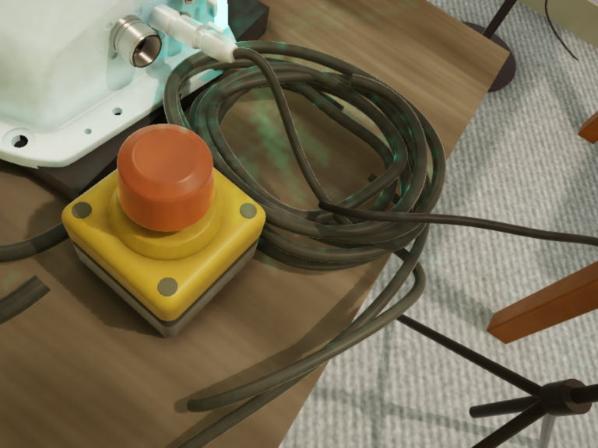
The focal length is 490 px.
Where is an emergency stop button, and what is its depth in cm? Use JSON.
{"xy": [154, 196], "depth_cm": 19.4}
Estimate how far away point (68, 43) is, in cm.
25.1
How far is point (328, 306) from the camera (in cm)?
29.9
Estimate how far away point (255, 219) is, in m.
0.251
